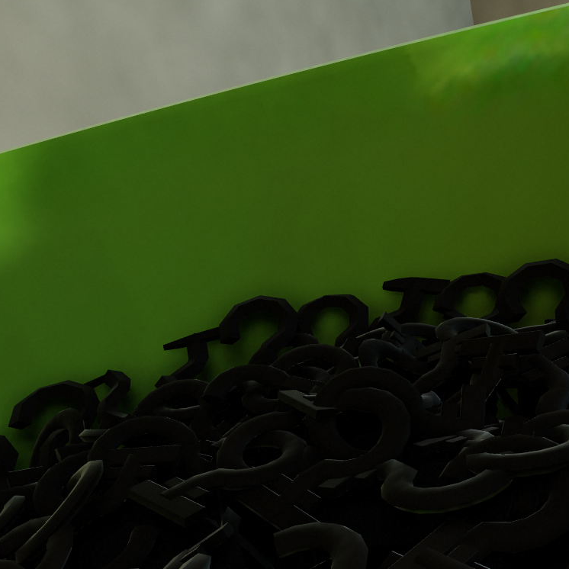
the spot at pixel (33, 44) z distance from camera ... 1459 millimetres
viewer distance to the spot at pixel (544, 551) ... 92 millimetres
farther from viewpoint the spot at pixel (308, 250) vs the spot at pixel (511, 437) ... the spot at pixel (308, 250)
farther target (the spot at pixel (510, 27), the spot at pixel (505, 516)) ... the spot at pixel (510, 27)
